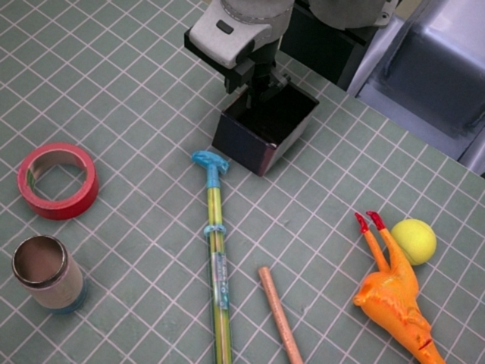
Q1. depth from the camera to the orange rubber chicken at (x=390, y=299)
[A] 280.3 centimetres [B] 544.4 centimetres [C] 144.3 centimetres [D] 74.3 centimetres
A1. [D]

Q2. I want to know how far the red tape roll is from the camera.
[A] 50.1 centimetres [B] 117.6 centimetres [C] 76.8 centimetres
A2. [C]

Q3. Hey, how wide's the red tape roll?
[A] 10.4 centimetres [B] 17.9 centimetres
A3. [A]

